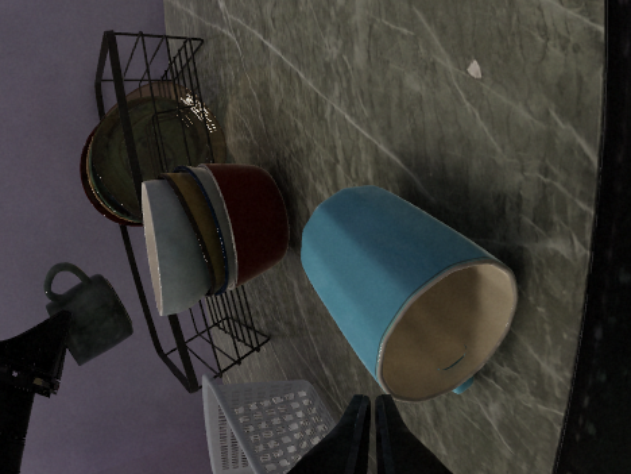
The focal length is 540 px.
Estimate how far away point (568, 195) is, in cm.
22.4
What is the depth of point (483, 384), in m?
0.305
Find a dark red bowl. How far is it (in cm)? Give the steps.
Pixel: (255, 188)
Edge pixels: (235, 163), (263, 272)
Size in the image = √((263 − 235)² + (272 − 163)²) = 113 px
Physical size ≈ 9.9 cm
Depth = focal length × physical size ÷ size in the image = 540 × 9.9 ÷ 113 = 47.3 cm
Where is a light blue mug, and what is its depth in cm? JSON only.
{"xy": [362, 272], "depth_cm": 24.5}
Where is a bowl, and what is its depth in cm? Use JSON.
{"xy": [174, 239], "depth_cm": 39.4}
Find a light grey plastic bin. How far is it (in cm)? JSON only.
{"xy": [243, 393], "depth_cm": 47.9}
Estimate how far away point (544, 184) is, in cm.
23.4
